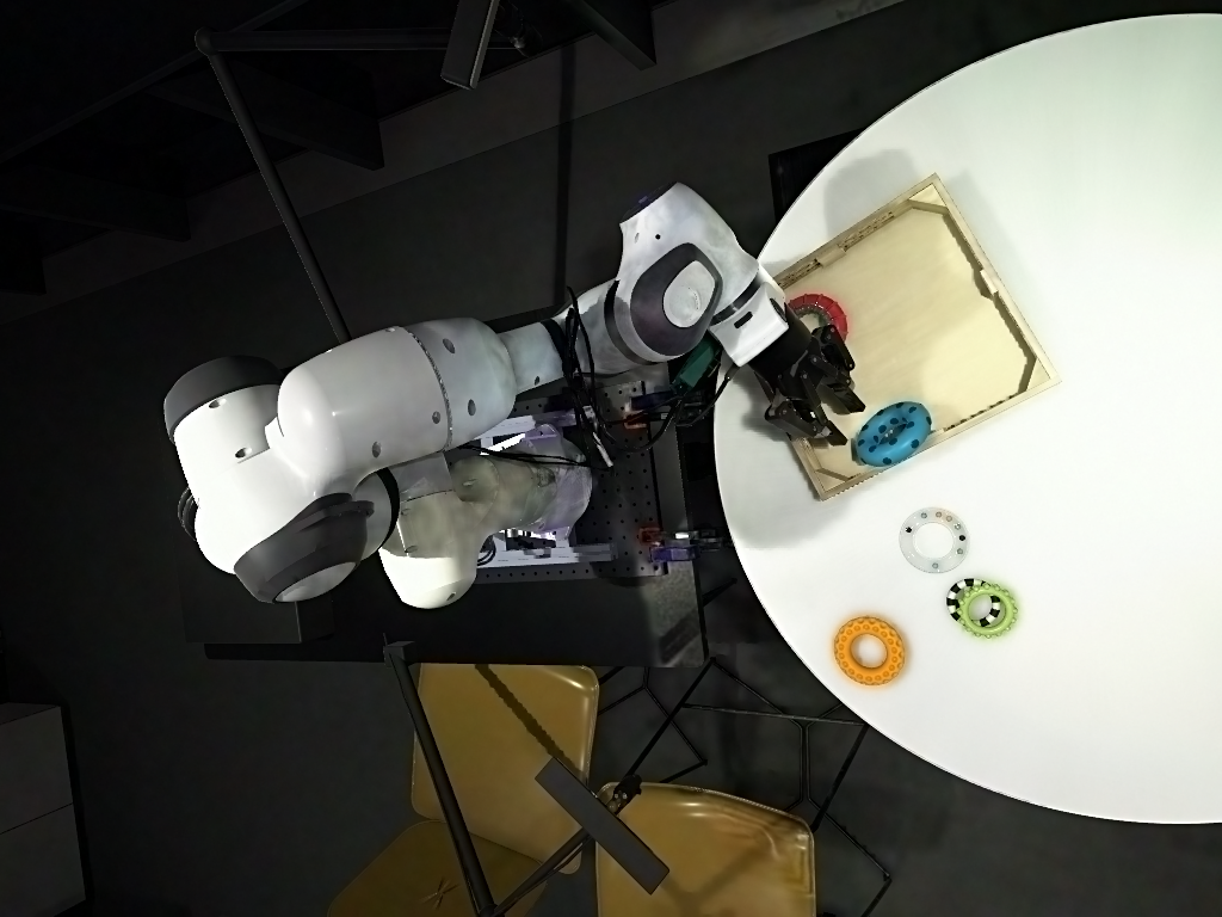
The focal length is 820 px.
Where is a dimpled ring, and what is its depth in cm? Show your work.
Pixel: (898, 656)
Edges: (843, 625), (894, 676)
Size in the image = sqrt((894 - 843)**2 + (676 - 625)**2) = 72 px
Physical size ~ 8.7 cm
Depth = focal length * physical size / size in the image = 820 * 8.7 / 72 = 99.1 cm
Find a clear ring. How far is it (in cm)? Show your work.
Pixel: (957, 528)
Edges: (934, 506), (934, 574)
Size in the image = 574 - 506 = 68 px
Physical size ~ 8.4 cm
Depth = focal length * physical size / size in the image = 820 * 8.4 / 68 = 101.3 cm
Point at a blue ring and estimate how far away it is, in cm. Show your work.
Pixel: (896, 447)
Edges: (856, 452), (930, 415)
Size in the image = sqrt((930 - 856)**2 + (452 - 415)**2) = 83 px
Physical size ~ 9.5 cm
Depth = focal length * physical size / size in the image = 820 * 9.5 / 83 = 93.9 cm
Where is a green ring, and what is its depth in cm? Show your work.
Pixel: (970, 594)
Edges: (981, 586), (992, 635)
Size in the image = sqrt((992 - 981)**2 + (635 - 586)**2) = 50 px
Physical size ~ 6.2 cm
Depth = focal length * physical size / size in the image = 820 * 6.2 / 50 = 101.7 cm
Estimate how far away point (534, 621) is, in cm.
141.3
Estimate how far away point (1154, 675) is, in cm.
93.0
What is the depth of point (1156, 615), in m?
0.93
